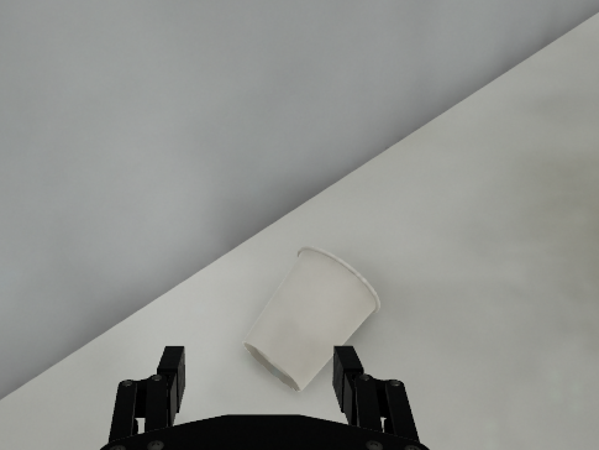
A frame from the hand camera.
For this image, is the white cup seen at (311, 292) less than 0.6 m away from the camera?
yes

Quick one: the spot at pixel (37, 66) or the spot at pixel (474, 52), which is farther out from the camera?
the spot at pixel (474, 52)

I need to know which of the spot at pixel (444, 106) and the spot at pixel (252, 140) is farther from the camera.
the spot at pixel (444, 106)

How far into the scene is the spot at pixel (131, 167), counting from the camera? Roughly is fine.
0.37 m

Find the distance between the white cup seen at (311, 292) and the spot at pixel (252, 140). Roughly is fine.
0.17 m

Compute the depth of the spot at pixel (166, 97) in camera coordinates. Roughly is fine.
0.36 m

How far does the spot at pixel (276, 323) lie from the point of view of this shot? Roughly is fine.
0.32 m

